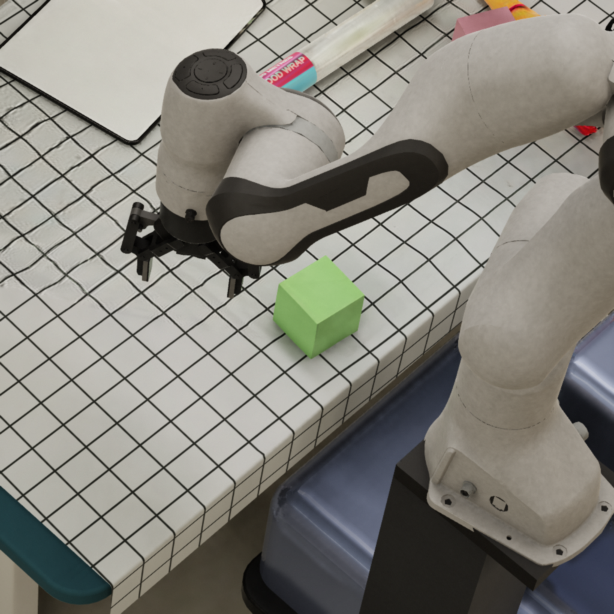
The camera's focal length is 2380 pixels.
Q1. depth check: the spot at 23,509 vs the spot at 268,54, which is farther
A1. the spot at 268,54

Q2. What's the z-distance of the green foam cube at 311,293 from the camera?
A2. 2.71 m

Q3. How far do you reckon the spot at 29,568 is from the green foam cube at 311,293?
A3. 0.45 m

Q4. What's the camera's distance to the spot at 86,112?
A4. 2.92 m

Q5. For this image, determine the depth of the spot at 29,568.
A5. 2.55 m

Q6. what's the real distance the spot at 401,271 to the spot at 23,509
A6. 0.55 m

